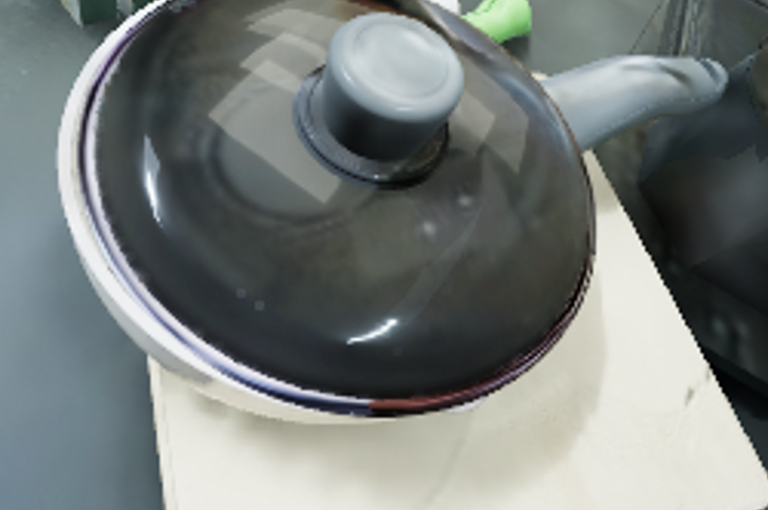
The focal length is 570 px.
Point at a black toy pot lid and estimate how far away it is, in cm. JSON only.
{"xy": [228, 133], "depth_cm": 10.9}
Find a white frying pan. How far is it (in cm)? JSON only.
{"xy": [207, 382], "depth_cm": 9.8}
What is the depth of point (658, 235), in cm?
30.4
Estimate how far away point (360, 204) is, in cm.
10.8
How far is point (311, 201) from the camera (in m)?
0.106
